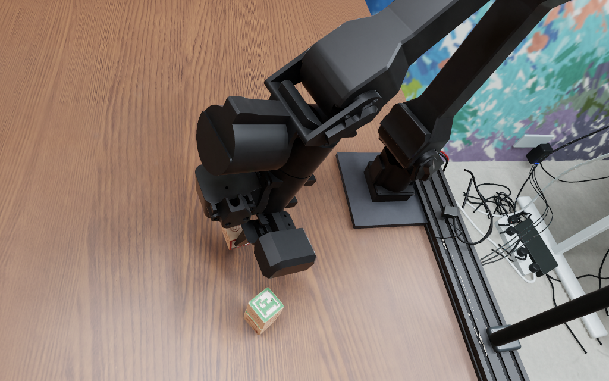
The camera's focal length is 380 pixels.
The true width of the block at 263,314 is 40 millimetres.
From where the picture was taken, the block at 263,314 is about 429 millimetres away.
